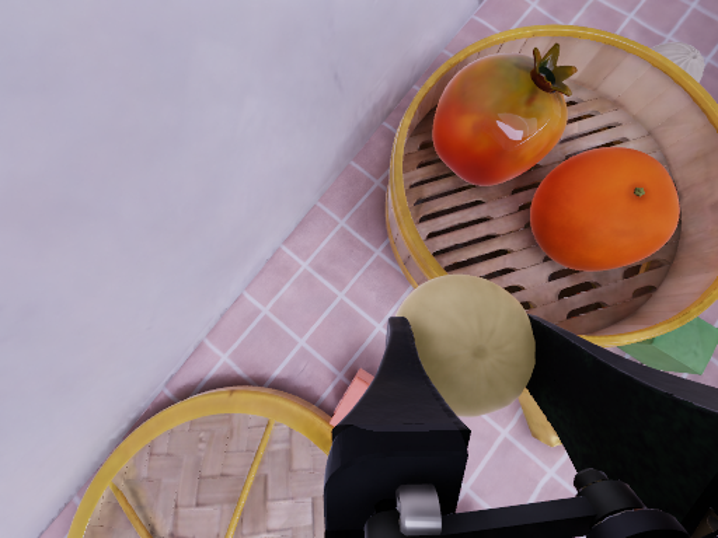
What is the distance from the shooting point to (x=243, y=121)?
0.136m

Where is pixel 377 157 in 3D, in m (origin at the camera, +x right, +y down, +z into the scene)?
(0.017, -0.098, 0.259)

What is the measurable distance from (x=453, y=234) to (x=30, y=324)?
0.742 ft

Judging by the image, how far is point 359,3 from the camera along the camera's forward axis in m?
0.152

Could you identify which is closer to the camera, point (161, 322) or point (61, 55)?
point (61, 55)

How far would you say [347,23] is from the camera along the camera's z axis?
0.153m

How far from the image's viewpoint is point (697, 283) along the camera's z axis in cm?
18.2

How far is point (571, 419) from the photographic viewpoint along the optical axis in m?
0.091

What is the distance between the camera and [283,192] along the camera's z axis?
20.5cm

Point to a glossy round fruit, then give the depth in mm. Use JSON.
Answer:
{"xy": [492, 118], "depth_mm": 159}

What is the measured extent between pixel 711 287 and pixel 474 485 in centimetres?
19.1

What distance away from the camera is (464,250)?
0.710ft

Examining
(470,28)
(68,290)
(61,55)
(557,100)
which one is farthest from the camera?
(470,28)

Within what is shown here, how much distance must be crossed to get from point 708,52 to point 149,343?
1.707ft

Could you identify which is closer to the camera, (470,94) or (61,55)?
(61,55)

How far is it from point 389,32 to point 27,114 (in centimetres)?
19.3

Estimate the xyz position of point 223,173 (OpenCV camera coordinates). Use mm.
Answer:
(-67, -47, 146)

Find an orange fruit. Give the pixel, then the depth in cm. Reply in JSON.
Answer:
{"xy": [610, 210], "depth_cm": 15.9}

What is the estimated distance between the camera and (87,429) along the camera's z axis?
0.184 meters
